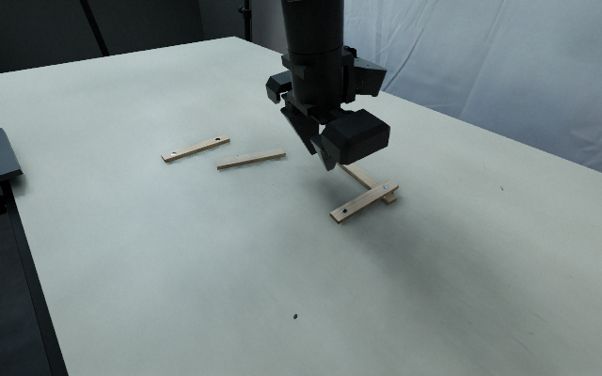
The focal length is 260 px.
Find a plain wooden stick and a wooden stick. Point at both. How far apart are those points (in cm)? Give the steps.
Plain wooden stick: at (253, 157), depth ~ 41.5 cm
Wooden stick: at (208, 143), depth ~ 43.8 cm
Difference across the image ~ 8.4 cm
Depth difference = 43.8 - 41.5 = 2.3 cm
Distance = sqrt(difference across the image**2 + depth difference**2) = sqrt(8.4**2 + 2.3**2) = 8.7 cm
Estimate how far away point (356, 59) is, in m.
0.32
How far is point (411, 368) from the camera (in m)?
0.22
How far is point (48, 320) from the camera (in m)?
0.25
